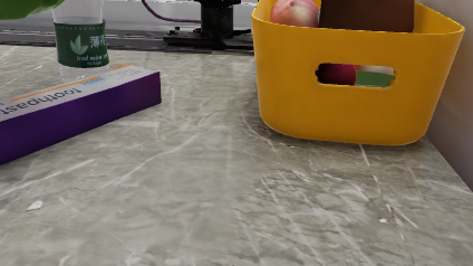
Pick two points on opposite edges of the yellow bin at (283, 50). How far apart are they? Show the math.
Actual span ~ 18.0 cm
Edges: (254, 57), (444, 80)
Span in the image = sqrt((444 - 254)**2 + (80 - 57)**2) = 191 px
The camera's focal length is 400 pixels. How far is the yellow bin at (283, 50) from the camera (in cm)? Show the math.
Distance from the camera = focal length * actual span / span in the image = 400 * 18.0 / 191 = 37.7 cm
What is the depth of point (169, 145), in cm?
38.5
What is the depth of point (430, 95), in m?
0.37
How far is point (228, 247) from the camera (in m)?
0.26
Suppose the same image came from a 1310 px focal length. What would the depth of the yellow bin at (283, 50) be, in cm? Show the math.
Distance from the camera = focal length * actual span / span in the image = 1310 * 18.0 / 191 = 123.5 cm
